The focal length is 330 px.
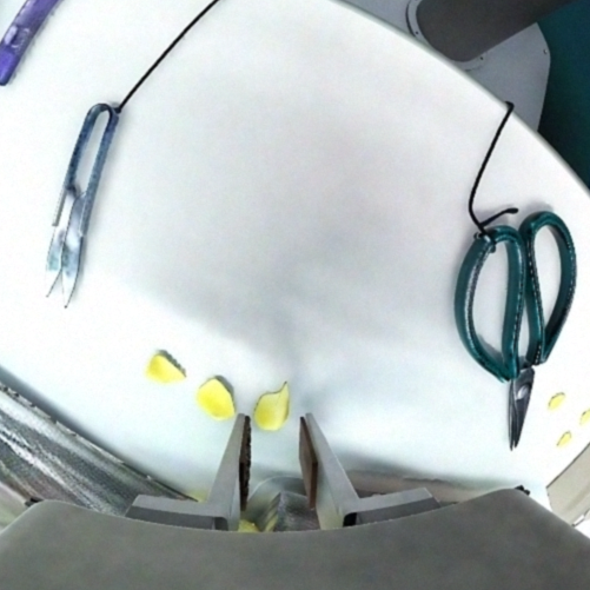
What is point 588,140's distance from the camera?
897mm

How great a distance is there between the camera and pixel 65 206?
0.123 m

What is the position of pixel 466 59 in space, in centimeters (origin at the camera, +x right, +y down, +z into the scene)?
(34.4, -43.0, 44.3)

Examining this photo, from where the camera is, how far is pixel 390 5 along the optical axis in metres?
0.425

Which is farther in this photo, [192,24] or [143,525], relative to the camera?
[192,24]

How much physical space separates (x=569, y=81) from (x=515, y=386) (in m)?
1.539

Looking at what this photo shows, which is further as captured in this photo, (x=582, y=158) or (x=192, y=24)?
(x=582, y=158)

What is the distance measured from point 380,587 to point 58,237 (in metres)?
0.177

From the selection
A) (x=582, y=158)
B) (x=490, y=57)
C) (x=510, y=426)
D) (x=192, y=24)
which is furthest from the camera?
(x=582, y=158)

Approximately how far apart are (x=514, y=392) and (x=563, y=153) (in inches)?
52.43

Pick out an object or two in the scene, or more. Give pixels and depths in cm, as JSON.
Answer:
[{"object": "small thread snips", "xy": [60, 249], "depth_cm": 12.9}, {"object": "green handled scissors", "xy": [525, 259], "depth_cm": 14.6}, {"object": "beige tote bag", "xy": [561, 477], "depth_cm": 24.0}, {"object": "purple strip", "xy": [26, 28], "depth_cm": 8.5}]

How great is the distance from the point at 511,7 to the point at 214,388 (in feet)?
1.845

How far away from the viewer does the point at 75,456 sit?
159 millimetres

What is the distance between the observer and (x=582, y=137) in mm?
891

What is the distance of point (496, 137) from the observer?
5.32 inches

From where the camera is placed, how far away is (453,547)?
0.166 ft

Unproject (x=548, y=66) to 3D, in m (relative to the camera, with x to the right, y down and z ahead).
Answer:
(0.636, -0.514, 0.475)

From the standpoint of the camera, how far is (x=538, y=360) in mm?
167
